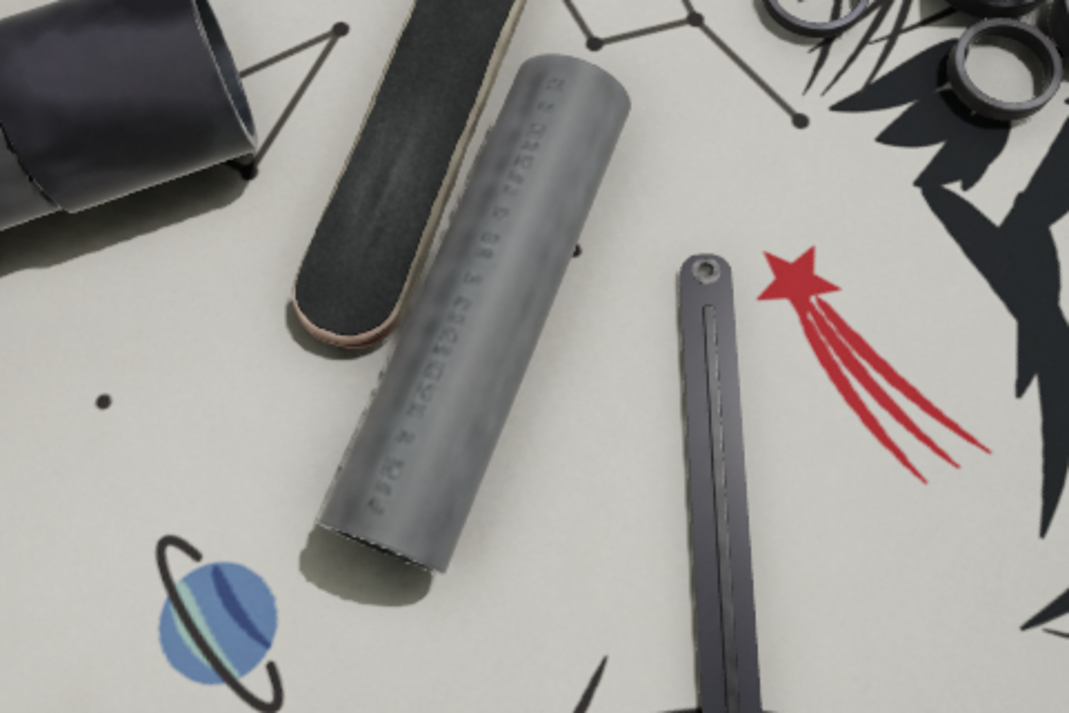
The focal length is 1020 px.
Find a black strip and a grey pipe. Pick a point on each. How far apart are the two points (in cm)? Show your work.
Black strip: pixel (710, 443), depth ≈ 17.6 cm
Grey pipe: pixel (470, 312), depth ≈ 16.2 cm
Offset in the image plane ≈ 4.6 cm
Depth offset = 17.6 − 16.2 = 1.4 cm
Total distance = √(offset in the image plane² + depth offset²) = √(4.6² + 1.4²) = 4.8 cm
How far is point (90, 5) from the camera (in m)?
0.168
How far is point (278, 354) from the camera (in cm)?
18.4
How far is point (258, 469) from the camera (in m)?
0.178
